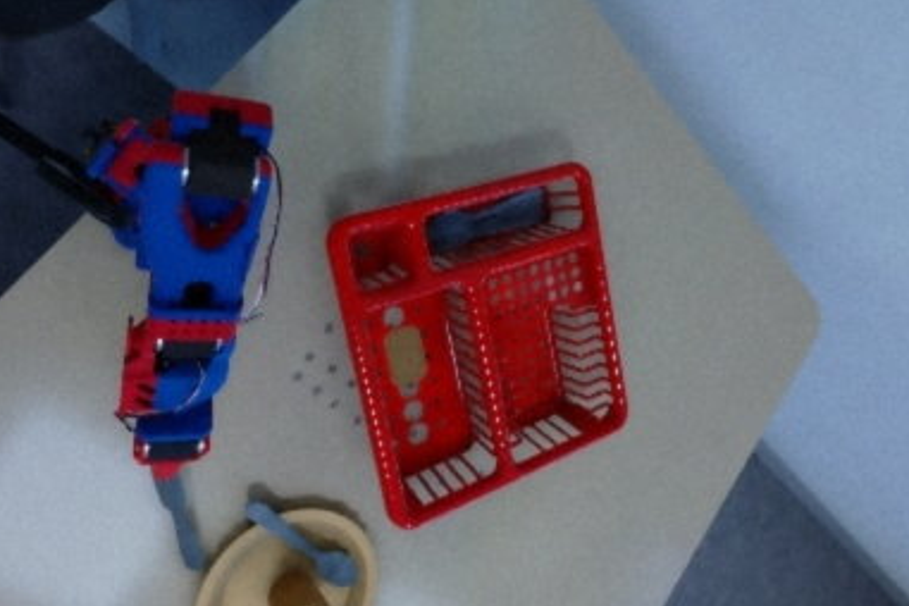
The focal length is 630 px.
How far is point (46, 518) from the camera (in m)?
0.501
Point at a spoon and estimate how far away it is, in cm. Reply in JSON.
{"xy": [339, 564], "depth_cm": 60.3}
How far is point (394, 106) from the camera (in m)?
0.612
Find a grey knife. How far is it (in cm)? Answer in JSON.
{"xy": [170, 487], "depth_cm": 50.6}
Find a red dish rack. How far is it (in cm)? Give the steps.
Location: (390, 246)
Endpoints: (453, 188), (519, 479)
Size in the image = sqrt((519 - 453)^2 + (479 - 188)^2) = 298 px
Real size ≈ 28.8 cm
Depth = focal length * real size / size in the image = 630 * 28.8 / 298 = 60.9 cm
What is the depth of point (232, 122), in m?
0.335
